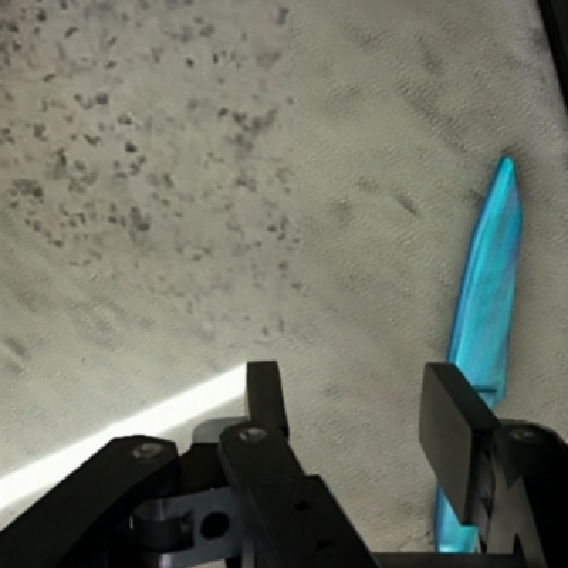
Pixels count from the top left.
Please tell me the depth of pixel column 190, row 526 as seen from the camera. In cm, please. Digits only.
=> 11.9
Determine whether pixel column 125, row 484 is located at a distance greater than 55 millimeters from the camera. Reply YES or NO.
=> YES
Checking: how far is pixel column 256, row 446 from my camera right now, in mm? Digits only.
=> 119
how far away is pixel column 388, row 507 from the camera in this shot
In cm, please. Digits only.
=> 30.8
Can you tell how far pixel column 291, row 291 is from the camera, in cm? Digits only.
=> 27.1
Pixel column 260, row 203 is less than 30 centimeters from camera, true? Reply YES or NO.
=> YES
